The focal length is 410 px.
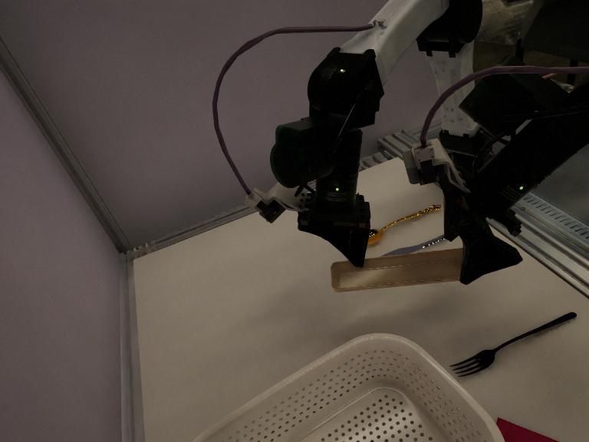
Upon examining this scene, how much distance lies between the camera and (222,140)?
0.547 meters

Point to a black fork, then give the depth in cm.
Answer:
(483, 355), 59.5 cm

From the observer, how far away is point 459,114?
2.442 feet

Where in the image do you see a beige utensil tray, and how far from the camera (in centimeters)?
[344,279], 62.5 centimeters

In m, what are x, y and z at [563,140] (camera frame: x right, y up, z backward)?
(0.263, 0.078, -0.404)

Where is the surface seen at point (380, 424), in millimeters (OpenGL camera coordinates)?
(114, -272, -552)

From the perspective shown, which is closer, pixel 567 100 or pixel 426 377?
pixel 567 100

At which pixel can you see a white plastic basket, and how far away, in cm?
(354, 347), 55.9 cm

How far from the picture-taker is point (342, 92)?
0.482 metres

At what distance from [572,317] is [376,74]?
462mm

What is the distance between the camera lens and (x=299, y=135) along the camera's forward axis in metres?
0.462

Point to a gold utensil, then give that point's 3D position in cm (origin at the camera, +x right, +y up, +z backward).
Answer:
[377,235], at (17.0, -3.1, -84.3)

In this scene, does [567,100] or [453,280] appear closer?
[567,100]

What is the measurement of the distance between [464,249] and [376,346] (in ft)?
0.590

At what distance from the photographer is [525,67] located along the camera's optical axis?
1.190 feet

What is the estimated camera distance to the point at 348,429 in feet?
1.827

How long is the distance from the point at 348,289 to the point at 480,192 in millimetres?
223

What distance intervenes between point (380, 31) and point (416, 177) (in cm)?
19.3

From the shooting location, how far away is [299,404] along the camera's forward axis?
0.551 metres

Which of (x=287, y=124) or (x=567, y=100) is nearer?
(x=567, y=100)

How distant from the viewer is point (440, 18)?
1.989ft
